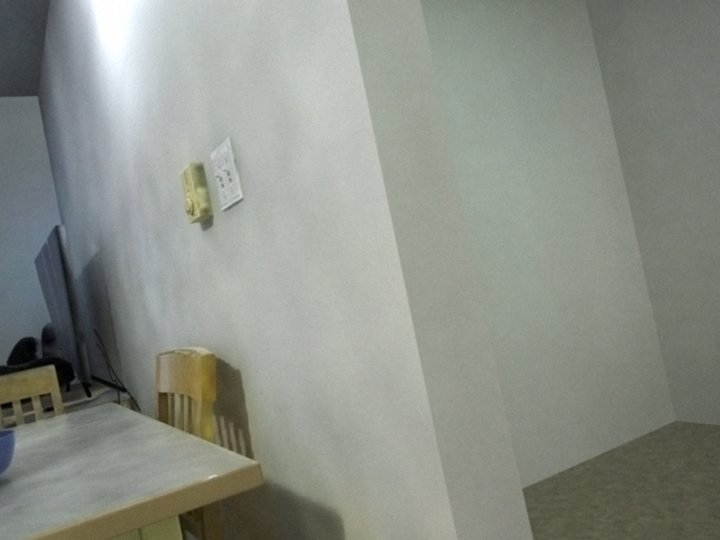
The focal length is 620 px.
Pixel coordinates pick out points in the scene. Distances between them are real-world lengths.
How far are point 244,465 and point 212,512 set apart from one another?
39.4 cm

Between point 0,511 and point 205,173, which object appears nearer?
point 0,511

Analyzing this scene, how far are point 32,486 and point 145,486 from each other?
262mm

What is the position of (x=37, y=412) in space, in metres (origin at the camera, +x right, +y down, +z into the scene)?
(-1.151, 0.508, 2.125)

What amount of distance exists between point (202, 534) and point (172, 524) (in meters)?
0.331

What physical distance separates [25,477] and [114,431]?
0.978 ft

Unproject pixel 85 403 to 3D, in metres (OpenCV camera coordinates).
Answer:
(-1.121, 0.541, 2.444)

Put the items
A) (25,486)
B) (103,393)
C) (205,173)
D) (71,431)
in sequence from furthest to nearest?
(103,393) → (71,431) → (205,173) → (25,486)

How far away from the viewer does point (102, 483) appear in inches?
35.29

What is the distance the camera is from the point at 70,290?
2.284m

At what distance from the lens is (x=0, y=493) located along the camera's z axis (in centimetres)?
94.6

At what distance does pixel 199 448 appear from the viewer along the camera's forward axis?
1008 mm

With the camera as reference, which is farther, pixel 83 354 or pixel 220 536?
pixel 83 354

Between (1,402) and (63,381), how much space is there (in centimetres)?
44.8

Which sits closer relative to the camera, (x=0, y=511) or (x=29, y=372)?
(x=0, y=511)

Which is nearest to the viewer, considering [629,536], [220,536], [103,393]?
[220,536]

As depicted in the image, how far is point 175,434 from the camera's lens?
1.165 meters

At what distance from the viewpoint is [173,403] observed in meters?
1.469

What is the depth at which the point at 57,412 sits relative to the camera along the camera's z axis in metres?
2.145

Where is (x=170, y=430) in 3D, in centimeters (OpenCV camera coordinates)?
(-38.3, 32.2, 122.2)

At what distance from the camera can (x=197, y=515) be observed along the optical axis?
1.349m

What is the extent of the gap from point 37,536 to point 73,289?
1757 millimetres

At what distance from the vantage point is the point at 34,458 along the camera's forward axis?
1.187m
